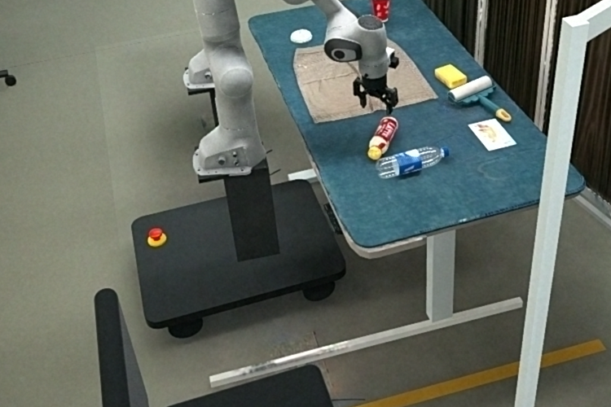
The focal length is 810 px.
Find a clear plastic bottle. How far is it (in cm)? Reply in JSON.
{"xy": [431, 158], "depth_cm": 237.9}
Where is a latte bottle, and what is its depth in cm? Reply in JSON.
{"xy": [388, 129], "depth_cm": 249.9}
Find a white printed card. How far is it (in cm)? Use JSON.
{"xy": [499, 139], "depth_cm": 250.9}
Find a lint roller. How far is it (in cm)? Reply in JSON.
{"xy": [471, 91], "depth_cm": 268.9}
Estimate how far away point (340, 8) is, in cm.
233.6
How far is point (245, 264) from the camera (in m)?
2.892
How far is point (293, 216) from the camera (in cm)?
309.7
